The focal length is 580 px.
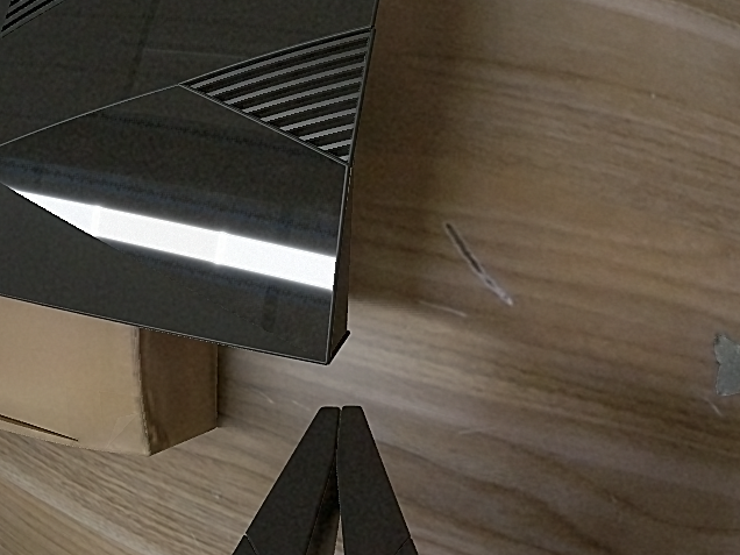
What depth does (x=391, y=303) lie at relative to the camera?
0.216 meters

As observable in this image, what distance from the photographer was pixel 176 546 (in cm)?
23.3

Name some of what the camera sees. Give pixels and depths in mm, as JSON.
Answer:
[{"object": "black router", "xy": [193, 165], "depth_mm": 138}]

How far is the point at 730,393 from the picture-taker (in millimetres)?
185

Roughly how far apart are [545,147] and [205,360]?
15.3 cm

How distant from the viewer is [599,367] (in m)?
0.198

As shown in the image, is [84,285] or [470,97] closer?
[84,285]

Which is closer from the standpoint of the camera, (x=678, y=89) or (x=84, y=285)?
(x=84, y=285)

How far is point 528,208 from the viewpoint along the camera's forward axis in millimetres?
206

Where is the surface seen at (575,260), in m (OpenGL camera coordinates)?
(0.074, 0.007, -0.202)

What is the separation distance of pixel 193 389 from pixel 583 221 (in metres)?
0.158

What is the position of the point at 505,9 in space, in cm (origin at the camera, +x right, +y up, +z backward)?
(5.3, 10.8, -21.1)

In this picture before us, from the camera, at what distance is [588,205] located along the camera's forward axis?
7.94 inches

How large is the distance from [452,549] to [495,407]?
60 millimetres

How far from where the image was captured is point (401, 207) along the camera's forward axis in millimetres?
217

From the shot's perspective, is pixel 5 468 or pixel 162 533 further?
pixel 5 468

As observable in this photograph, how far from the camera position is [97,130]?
0.142m

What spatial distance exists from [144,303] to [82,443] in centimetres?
7.2
